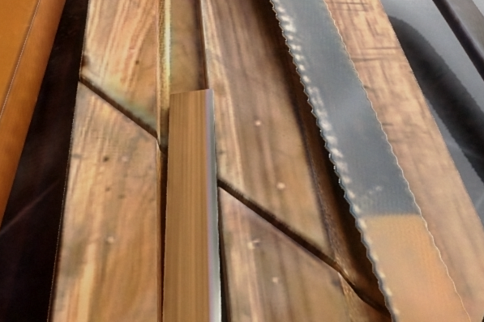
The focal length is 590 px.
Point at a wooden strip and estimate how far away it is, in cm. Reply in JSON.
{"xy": [193, 188], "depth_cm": 21.2}
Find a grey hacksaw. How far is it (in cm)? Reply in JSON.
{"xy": [346, 103], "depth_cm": 23.5}
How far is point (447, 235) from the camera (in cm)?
20.5
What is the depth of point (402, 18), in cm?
33.9
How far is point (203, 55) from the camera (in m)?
0.27
